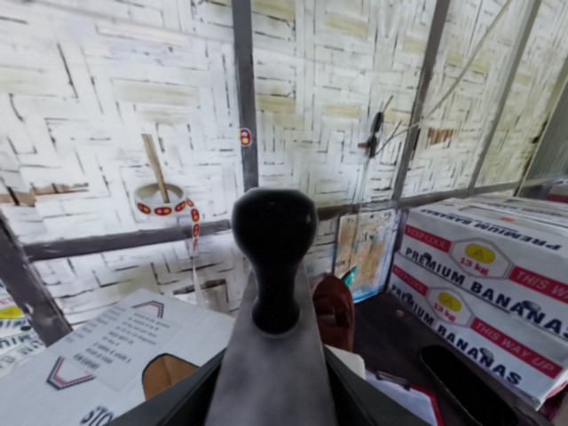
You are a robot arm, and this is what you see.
**Would the banana carton at 474,319 be more than 50 inches from the camera in this shot?**
No.

**Give the depth of the sticker roll at 175,206 relative to the camera. (in inches) Leave out the unit.**
15.6

**How far is the stamp at 256,377 from where the picture was taken (inches)? Leave out the unit.**
2.4

**Compared with pixel 549,323, is pixel 485,305 closer to the camera?**
No.

